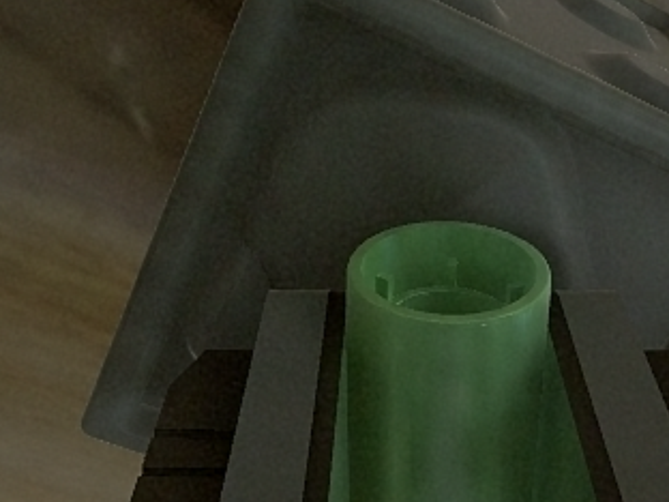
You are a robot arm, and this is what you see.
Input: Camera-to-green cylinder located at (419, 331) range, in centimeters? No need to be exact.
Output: 7 cm
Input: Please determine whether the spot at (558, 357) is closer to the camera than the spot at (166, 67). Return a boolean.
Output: true
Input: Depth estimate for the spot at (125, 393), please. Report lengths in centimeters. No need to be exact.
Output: 10 cm
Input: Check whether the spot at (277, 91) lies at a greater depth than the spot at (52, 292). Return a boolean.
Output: false
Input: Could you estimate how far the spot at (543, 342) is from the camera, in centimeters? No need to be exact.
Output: 7 cm
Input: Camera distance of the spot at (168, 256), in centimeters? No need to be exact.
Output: 9 cm
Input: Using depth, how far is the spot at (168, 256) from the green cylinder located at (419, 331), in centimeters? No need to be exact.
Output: 3 cm
